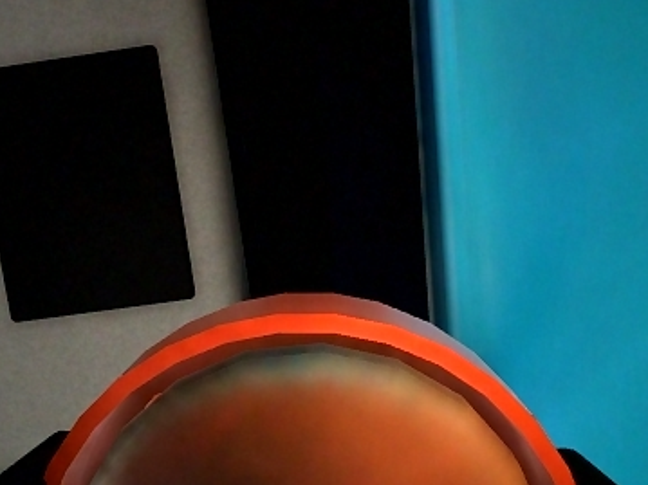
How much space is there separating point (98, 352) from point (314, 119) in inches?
12.54

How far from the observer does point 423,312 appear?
0.981m

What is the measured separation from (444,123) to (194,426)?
135mm

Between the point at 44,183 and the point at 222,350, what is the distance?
68.1 centimetres

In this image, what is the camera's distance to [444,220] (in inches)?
8.58

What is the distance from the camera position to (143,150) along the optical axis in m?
0.761

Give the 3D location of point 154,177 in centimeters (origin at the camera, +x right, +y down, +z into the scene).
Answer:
(-13.2, -5.0, 76.4)

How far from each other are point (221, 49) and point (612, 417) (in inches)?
26.79

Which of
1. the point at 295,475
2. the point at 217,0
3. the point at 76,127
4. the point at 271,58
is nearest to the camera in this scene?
the point at 295,475

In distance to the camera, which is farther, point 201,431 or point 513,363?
point 513,363

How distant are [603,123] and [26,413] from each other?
0.676 meters

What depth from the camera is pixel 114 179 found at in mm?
764

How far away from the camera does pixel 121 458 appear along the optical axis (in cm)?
9.4

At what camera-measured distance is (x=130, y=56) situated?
75.2 cm

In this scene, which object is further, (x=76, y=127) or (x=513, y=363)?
(x=76, y=127)

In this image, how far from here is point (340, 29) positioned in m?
0.947

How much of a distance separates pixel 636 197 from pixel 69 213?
0.613 m

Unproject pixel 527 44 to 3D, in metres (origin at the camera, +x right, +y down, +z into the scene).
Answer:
(0.043, -0.042, 0.211)

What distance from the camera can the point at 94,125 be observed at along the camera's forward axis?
0.759 metres

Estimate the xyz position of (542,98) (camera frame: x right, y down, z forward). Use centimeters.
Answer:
(4.6, -3.1, 21.3)

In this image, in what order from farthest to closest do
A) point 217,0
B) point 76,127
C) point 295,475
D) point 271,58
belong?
point 271,58
point 217,0
point 76,127
point 295,475

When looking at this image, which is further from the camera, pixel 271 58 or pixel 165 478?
pixel 271 58

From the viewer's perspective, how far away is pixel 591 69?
21.2 centimetres
